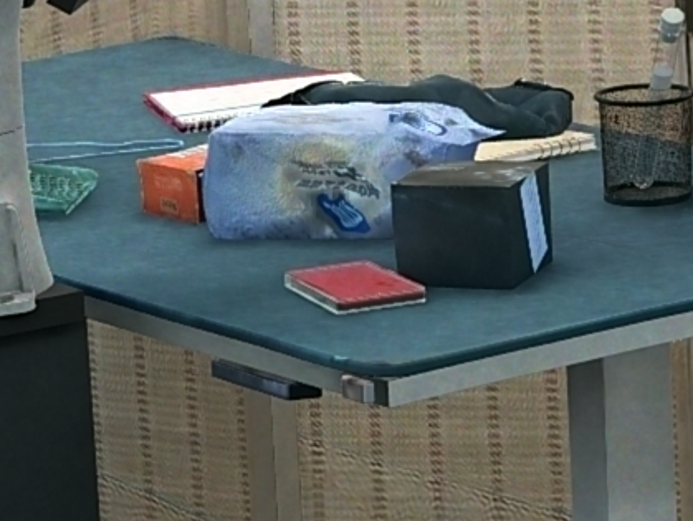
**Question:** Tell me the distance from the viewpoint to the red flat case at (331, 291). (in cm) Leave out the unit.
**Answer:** 386

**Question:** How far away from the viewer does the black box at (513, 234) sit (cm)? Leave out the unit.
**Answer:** 388

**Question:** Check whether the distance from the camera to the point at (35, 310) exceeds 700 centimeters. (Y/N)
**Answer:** N

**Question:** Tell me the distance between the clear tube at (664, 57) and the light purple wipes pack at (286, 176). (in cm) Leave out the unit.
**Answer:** 35

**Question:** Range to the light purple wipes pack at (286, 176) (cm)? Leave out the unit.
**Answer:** 410

